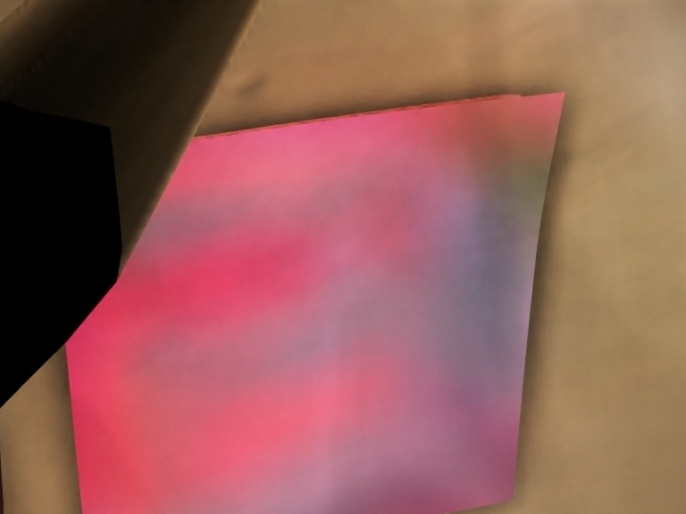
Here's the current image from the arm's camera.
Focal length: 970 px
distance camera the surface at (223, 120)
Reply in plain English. Relative to the camera, the surface at (223, 120) sits at a depth of 130 mm.
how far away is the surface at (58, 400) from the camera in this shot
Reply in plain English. The estimated depth of the surface at (58, 400) from the camera is 138 mm.
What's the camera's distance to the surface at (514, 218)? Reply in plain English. The scene depth at the surface at (514, 218) is 122 mm.
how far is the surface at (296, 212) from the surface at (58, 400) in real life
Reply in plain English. distance from the surface at (58, 400) to the surface at (296, 212) is roughly 45 mm
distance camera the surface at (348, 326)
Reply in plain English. Looking through the camera, the surface at (348, 326) is about 130 mm away.
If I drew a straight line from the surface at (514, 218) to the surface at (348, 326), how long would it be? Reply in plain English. The distance from the surface at (514, 218) to the surface at (348, 326) is 26 mm.
